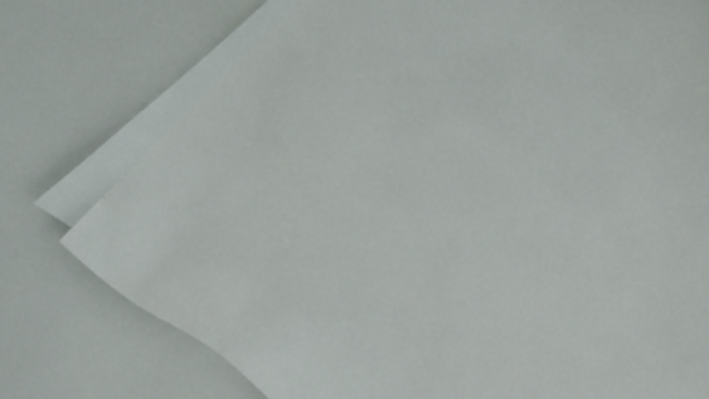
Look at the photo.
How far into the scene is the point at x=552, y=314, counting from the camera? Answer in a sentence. The distance between the camera and the point at x=552, y=314 comes out to 11.9 inches.
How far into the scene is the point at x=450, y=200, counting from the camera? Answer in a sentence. The distance between the camera and the point at x=450, y=200 comes out to 11.3 inches.
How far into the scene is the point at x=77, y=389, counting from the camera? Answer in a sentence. The distance between the camera and the point at x=77, y=389 comes out to 12.6 inches.
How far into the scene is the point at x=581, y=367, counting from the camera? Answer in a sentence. The distance between the camera and the point at x=581, y=367 comes out to 12.2 inches.
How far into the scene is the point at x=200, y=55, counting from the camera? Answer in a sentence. The distance between the camera and the point at x=200, y=55 comes out to 10.8 inches.
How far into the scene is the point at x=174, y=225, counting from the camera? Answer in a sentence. The distance between the camera and the point at x=174, y=225 comes out to 11.4 inches.
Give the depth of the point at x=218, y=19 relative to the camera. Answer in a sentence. Measured from the camera, the point at x=218, y=19 is 10.6 inches away.
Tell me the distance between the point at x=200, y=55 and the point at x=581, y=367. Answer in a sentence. The point at x=581, y=367 lies at a distance from the point at x=200, y=55 of about 4.8 inches.
